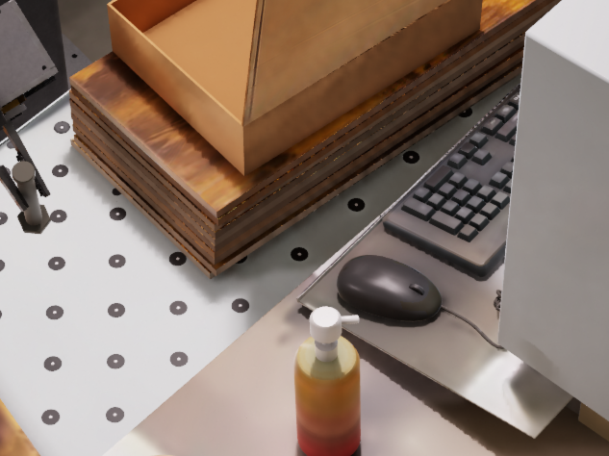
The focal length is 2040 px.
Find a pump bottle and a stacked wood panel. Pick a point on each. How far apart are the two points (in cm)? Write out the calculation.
Pump bottle: pixel (321, 441), depth ≈ 200.6 cm
Stacked wood panel: pixel (134, 160), depth ≈ 236.4 cm
Difference across the image ≈ 32.4 cm
Depth difference = 236.4 − 200.6 = 35.8 cm
Distance = √(difference across the image² + depth difference²) = √(32.4² + 35.8²) = 48.3 cm
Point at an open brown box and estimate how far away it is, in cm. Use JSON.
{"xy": [258, 82], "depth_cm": 215.9}
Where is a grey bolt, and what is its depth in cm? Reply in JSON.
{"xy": [25, 169], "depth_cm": 191.6}
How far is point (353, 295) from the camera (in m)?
2.123
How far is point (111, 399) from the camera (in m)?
2.245
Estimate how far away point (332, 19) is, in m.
2.162
